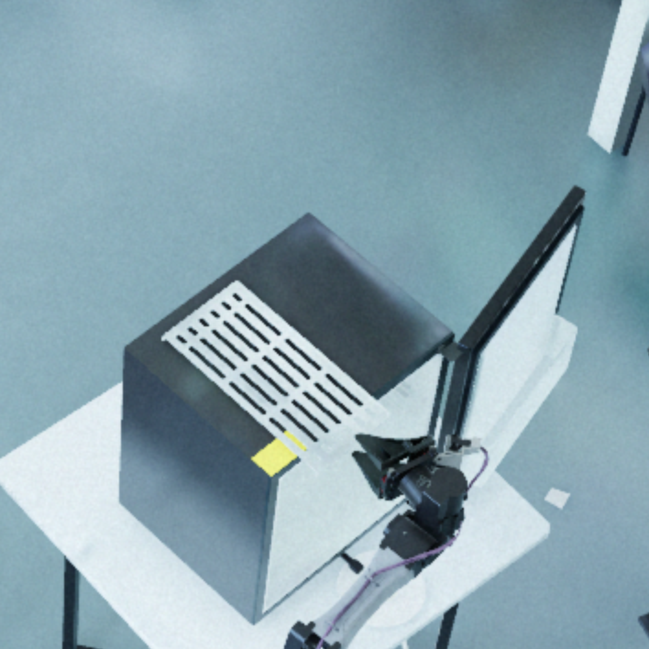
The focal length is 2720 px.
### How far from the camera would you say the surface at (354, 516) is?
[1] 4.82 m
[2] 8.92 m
1

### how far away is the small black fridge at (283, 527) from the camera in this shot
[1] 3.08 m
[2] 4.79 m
2

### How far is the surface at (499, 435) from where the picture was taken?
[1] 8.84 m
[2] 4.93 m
2

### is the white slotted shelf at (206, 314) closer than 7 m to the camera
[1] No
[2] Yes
2

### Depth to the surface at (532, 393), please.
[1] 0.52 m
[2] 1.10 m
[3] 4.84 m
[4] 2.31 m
3

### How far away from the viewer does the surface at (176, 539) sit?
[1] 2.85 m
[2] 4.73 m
2

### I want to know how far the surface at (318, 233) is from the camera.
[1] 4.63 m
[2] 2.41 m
1

